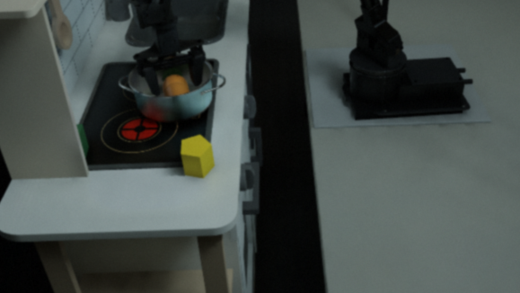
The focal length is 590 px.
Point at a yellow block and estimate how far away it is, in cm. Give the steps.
Location: (198, 154)
Edges: (194, 136), (200, 177)
Apparent size = √((200 − 194)² + (177 − 136)²) = 41 px
Actual size ≈ 5.3 cm
Depth = focal length × actual size / apparent size = 590 × 5.3 / 41 = 76.3 cm
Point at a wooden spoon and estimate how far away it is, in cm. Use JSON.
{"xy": [59, 33], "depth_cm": 83.6}
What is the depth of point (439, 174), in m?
0.930
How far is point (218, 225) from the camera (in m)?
0.687
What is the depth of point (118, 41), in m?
1.058
